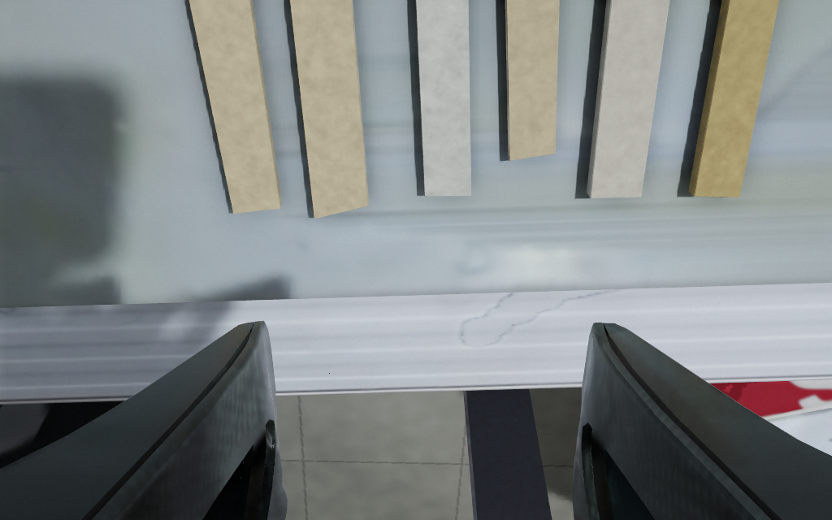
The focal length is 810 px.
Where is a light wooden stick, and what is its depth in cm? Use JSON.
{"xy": [328, 41], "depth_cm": 16.9}
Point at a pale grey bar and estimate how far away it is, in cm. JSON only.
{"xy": [439, 71], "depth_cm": 17.3}
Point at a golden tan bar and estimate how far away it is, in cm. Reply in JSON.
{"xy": [724, 146], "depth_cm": 18.3}
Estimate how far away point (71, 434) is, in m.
0.06
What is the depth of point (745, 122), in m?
0.18
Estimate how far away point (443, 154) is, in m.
0.18
